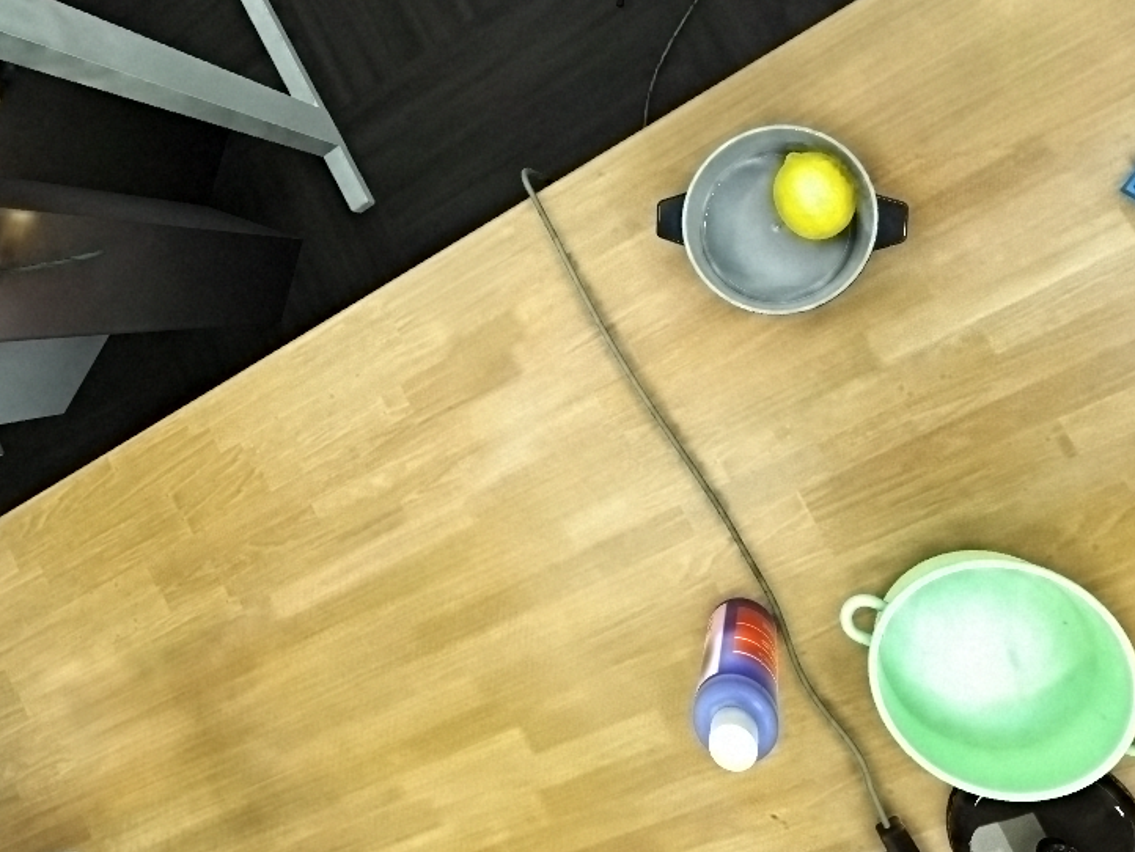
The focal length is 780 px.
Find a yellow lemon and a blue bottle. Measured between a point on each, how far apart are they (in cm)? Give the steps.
Yellow lemon: pixel (830, 198), depth ≈ 51.3 cm
Blue bottle: pixel (738, 679), depth ≈ 46.2 cm
Difference in the image plane ≈ 30.2 cm
Depth difference = 51.3 − 46.2 = 5.1 cm
Total distance = √(difference in the image plane² + depth difference²) = √(30.2² + 5.1²) = 30.6 cm
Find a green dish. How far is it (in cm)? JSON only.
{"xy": [1033, 651], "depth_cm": 53.5}
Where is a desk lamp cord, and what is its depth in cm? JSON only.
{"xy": [607, 338], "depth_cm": 59.6}
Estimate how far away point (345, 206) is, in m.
1.52
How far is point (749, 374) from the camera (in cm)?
58.4
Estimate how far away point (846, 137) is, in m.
0.56
